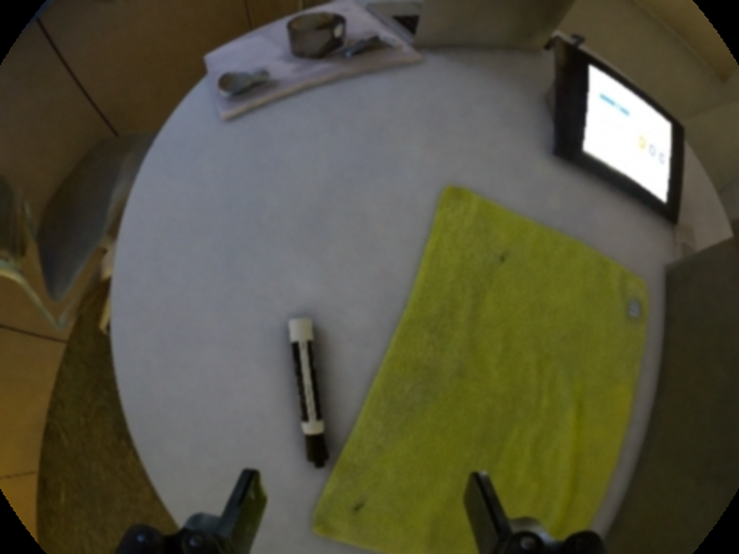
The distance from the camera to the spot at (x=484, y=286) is 25.7 centimeters.
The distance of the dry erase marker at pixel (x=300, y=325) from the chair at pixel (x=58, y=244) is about 86.4 centimeters.
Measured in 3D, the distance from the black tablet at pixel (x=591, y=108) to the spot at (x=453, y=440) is 46.0 centimeters.
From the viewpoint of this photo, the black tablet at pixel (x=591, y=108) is 28.8 centimeters away.
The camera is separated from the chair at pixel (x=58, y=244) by 48.2 centimeters.
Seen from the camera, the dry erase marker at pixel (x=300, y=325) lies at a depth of 22.3 centimeters.
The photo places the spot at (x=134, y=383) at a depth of 21.1 centimeters.
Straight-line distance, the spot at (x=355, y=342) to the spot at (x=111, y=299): 27.2 centimeters.
